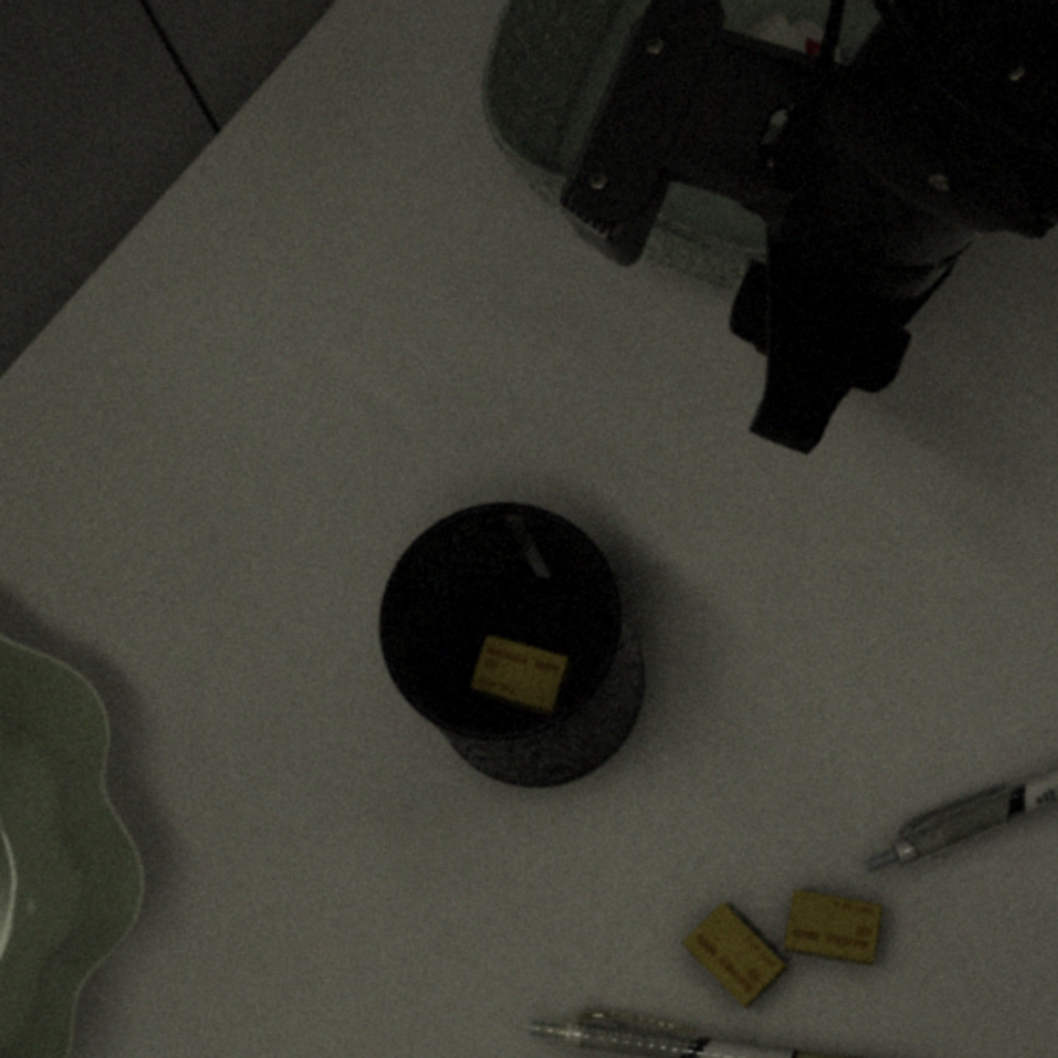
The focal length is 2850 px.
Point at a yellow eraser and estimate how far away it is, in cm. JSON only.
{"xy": [756, 962], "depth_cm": 101.7}
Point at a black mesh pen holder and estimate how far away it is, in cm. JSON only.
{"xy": [531, 611], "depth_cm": 106.8}
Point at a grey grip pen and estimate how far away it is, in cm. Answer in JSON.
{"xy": [1024, 800], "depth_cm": 102.2}
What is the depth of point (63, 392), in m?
1.115
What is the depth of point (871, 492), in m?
1.069
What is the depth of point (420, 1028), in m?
1.037
